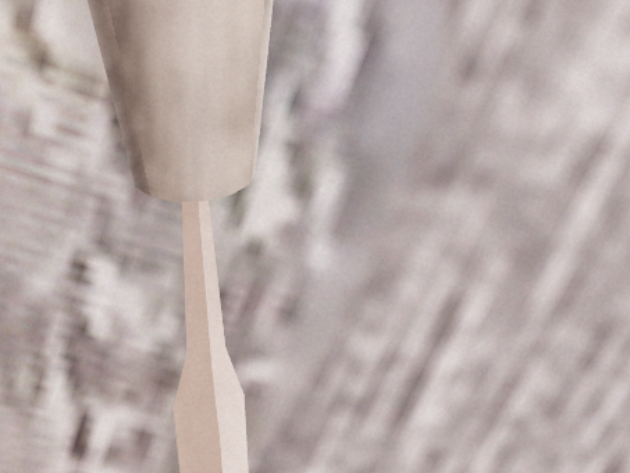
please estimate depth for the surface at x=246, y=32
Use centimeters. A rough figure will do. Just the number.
8

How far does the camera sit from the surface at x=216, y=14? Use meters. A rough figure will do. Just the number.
0.08

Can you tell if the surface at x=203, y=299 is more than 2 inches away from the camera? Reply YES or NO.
YES

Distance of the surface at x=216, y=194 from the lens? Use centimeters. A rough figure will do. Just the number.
9

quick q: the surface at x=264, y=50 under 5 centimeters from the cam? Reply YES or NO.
NO

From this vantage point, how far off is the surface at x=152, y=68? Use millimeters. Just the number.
83

